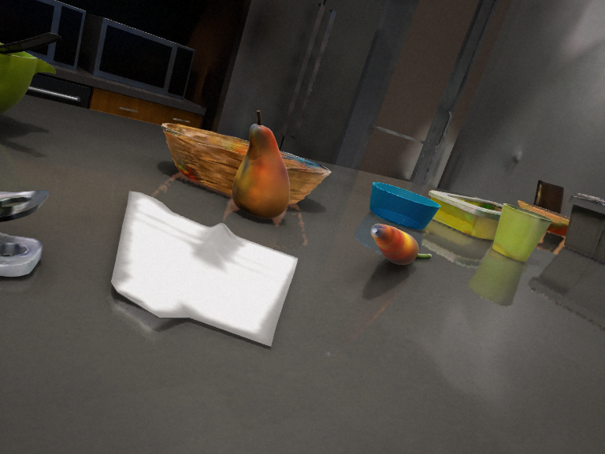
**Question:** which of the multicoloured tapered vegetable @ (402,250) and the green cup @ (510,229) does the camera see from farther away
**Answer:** the green cup

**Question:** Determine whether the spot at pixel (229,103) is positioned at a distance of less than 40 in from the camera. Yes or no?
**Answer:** no

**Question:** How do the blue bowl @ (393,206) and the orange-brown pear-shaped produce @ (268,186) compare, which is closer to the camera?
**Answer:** the orange-brown pear-shaped produce

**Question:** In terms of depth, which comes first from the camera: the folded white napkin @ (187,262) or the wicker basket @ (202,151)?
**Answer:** the folded white napkin

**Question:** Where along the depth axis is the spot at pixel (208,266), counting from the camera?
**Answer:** approx. 12.9 in

